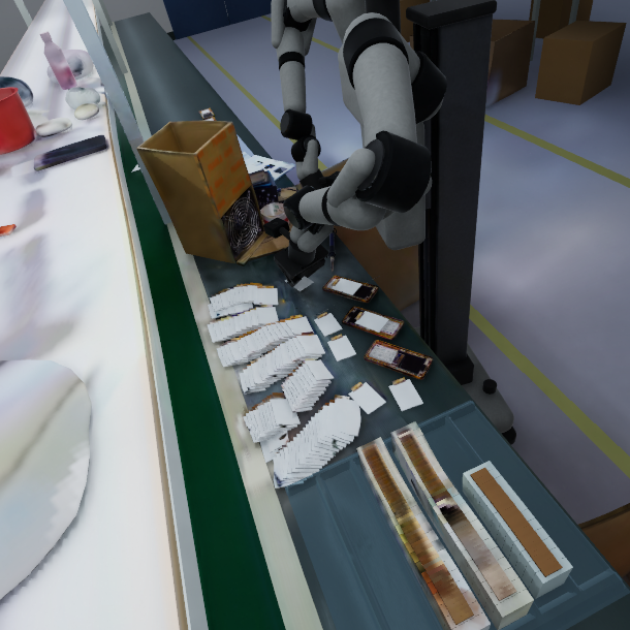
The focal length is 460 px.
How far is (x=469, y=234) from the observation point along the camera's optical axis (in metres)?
1.114

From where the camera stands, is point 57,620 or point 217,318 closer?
point 57,620

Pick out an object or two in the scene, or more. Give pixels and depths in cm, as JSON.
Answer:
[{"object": "tall cardboard box", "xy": [174, 160], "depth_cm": 103.2}]

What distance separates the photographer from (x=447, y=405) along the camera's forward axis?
79.8cm

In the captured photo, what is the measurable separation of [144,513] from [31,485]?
9.5cm

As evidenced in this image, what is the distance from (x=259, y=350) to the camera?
3.108 feet

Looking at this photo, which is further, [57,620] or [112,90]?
[112,90]

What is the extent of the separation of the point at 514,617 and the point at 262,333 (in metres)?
0.639

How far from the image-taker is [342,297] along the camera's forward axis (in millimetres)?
1047

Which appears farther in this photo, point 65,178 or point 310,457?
point 65,178

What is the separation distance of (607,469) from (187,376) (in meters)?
1.283

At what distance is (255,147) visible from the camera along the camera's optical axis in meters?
1.757

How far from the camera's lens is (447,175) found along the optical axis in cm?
99.5

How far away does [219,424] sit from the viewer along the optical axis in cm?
85.7

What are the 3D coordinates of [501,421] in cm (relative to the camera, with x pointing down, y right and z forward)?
(31.6, 55.1, 136.8)

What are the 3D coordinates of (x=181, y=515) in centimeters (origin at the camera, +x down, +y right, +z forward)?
(15.9, -10.6, 36.6)

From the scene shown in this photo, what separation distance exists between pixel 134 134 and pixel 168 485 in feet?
3.571

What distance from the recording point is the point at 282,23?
109.5 cm
